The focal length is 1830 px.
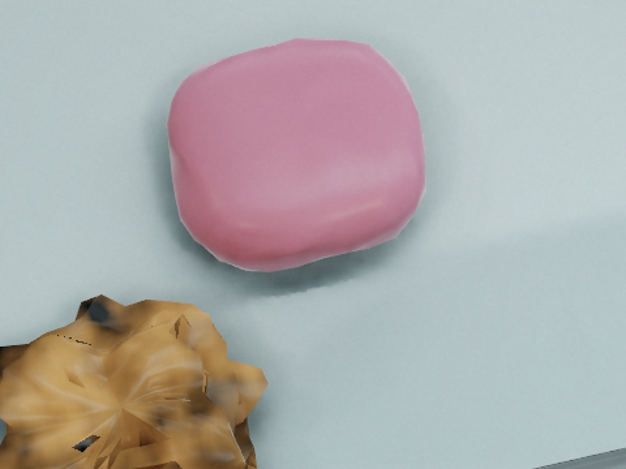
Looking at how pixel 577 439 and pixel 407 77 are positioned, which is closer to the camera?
pixel 577 439

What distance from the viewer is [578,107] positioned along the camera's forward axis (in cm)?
63.9

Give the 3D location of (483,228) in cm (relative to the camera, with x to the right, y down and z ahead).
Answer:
(5.8, -0.2, 62.0)

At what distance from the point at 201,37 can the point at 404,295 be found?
122 mm

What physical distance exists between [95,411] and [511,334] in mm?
140

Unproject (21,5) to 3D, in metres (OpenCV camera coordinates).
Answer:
(-0.105, -0.082, 0.659)

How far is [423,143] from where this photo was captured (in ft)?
1.99

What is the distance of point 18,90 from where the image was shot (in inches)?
25.38

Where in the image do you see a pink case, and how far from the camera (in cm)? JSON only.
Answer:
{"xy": [274, 170], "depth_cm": 59.2}

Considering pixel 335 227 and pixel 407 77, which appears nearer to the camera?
pixel 335 227

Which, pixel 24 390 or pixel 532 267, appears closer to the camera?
pixel 24 390

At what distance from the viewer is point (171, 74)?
64.6 centimetres

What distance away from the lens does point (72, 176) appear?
63.0cm

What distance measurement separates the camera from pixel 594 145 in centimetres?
63.3

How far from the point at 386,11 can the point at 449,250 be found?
0.10m

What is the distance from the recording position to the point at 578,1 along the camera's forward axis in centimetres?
65.7

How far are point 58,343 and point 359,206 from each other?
10.6 cm

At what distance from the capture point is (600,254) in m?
0.62
